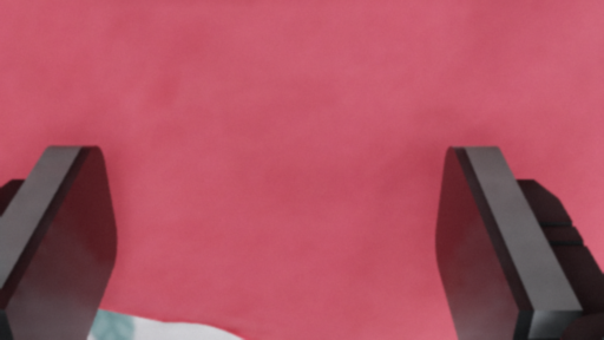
what is distance of point 571,135 to the camera
I need it in centimeters. No need to be exact. Answer in a sentence. Answer: That's 12 centimetres.
How far is it from point 395,252 over to point 191,268? I need it in centimeters. No need to be exact. Answer in a sentence. Answer: That's roughly 4 centimetres.
How much is the distance from point 466,28 to point 371,177? I need it in centimeters. No need to be exact. Answer in a sentence. Answer: It's about 3 centimetres.
How far is point 506,230 from point 480,103? I need it in centimeters. No need to be exact. Tell me briefly. Answer: Best guess: 4 centimetres.
Compute the depth of point 395,252 in camera coordinates. I need it in centimeters. No need to be exact. Answer in a sentence. Answer: The camera is 14 centimetres from point 395,252.
Please identify which of point 506,230 and point 466,28 is nearest the camera. Answer in a sentence. Answer: The nearer one is point 506,230.
which of point 191,268 and point 480,103 does the camera see from farther away
Answer in a sentence. Answer: I'd go with point 191,268.
How far does point 371,177 lie from the point of view of this shot? I need it in centimeters. No need to be exact. Tell me briefly. Answer: Looks like 13 centimetres.
